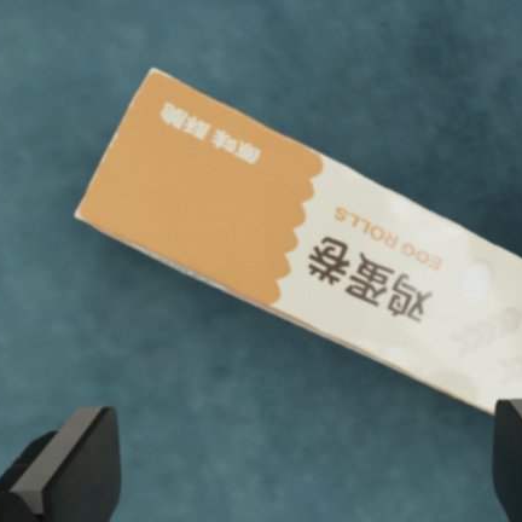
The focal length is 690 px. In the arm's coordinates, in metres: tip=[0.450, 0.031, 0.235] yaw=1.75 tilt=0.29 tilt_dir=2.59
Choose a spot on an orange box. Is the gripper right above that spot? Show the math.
Orange box: pixel (305, 250)
Where the gripper would land: (240, 359)
Error right in the picture ≈ 0.013 m
Error up in the picture ≈ 0.043 m
Picture right, in the arm's axes = (cos(yaw), sin(yaw)) = (cos(1.75), sin(1.75)) = (-0.178, 0.984)
Picture up, in the arm's axes = (-sin(yaw), cos(yaw)) = (-0.984, -0.178)
Move = error right × picture right + error up × picture up = 0.013 × (-0.178, 0.984) + 0.043 × (-0.984, -0.178) = (-0.045, 0.005) m
Goal = tip + move = (0.450, 0.031) + (-0.045, 0.005) = (0.405, 0.036) m
Length of the move = √((-0.045)² + 0.005²) = 0.045 m
Lined up (within 0.02 m)? 0.045 ≥ 0.02, so no
